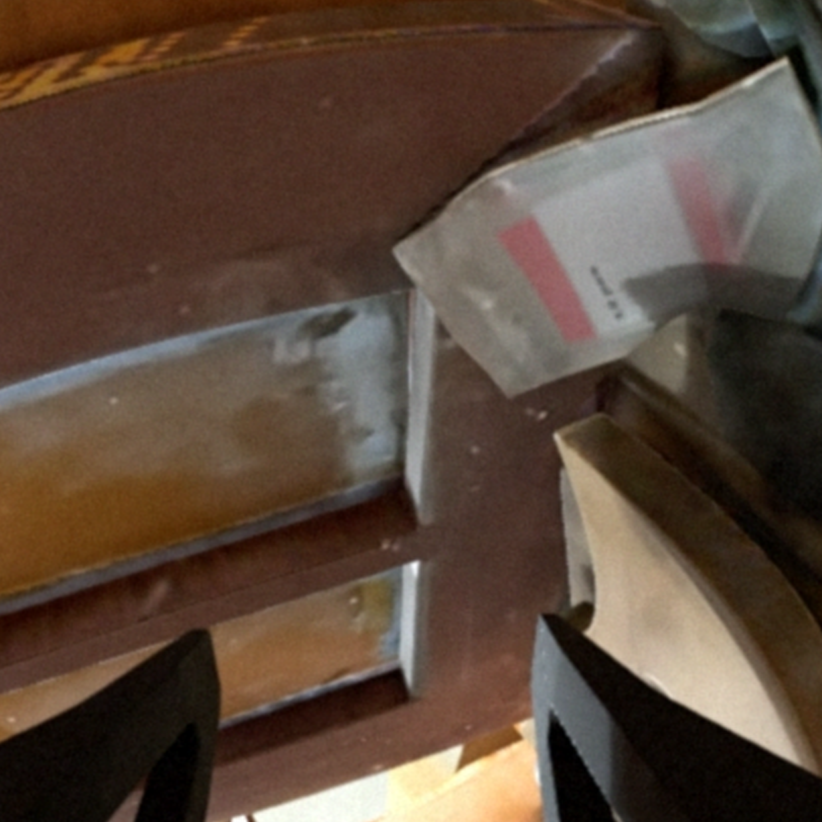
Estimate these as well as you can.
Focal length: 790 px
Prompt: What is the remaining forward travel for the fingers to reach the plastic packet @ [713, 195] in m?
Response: around 0.096m

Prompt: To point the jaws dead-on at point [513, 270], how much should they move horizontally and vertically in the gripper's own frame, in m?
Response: 0.034m right / 0.031m up

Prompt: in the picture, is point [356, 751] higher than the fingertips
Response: no

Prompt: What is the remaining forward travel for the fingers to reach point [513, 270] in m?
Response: around 0.126m

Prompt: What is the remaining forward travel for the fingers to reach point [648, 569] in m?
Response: around 0.060m

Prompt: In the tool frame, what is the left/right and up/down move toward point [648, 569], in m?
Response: 0.063m right / 0.025m down

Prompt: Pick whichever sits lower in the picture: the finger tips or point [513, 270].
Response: the finger tips

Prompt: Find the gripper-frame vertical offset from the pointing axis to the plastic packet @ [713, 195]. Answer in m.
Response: 0.059m up

